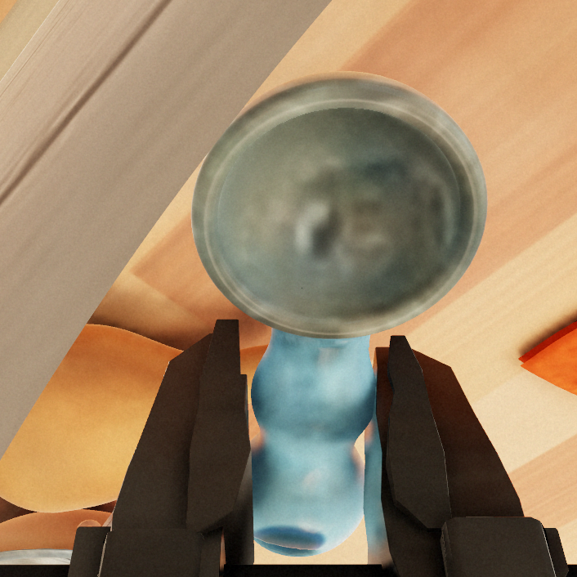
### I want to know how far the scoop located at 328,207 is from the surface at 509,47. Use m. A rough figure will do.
0.07

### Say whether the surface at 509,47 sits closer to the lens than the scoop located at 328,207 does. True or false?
False

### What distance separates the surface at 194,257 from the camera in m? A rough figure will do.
0.19

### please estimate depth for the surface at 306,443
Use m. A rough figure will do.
0.12

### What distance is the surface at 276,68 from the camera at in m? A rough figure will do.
0.16

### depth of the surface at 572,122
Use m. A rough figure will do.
0.17

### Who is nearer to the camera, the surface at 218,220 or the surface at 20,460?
surface at 218,220

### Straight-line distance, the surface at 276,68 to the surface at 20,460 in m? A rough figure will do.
0.10

